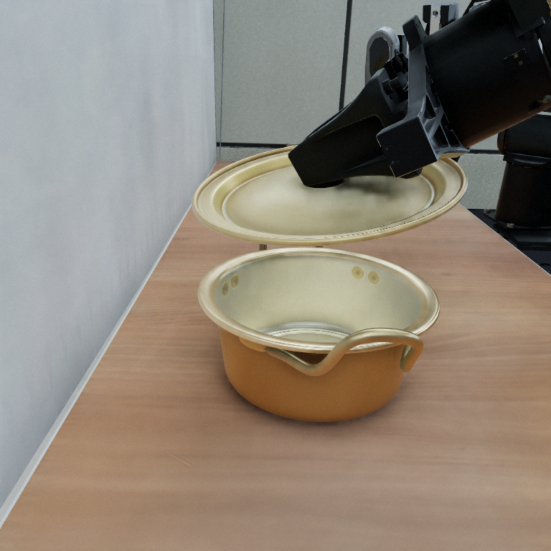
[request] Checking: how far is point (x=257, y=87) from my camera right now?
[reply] 109.1 centimeters
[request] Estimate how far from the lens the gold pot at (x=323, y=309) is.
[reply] 44.0 centimeters
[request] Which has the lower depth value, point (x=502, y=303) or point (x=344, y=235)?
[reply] point (x=344, y=235)
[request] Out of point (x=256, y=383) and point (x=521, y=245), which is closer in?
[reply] point (x=256, y=383)
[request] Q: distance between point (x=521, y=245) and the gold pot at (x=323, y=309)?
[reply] 41.0 centimeters
